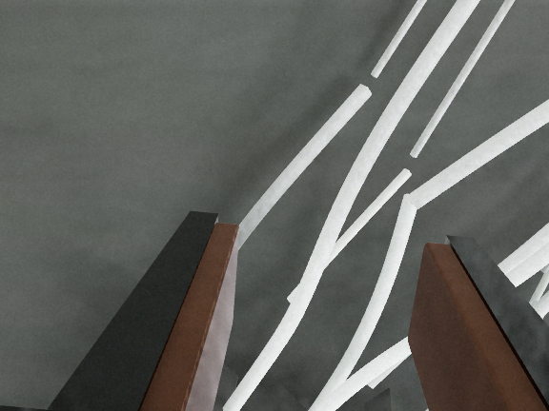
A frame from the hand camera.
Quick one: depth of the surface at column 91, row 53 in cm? 15.9 cm.
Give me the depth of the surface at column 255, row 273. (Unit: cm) 17.8 cm.
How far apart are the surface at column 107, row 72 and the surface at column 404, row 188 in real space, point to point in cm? 8.6 cm.
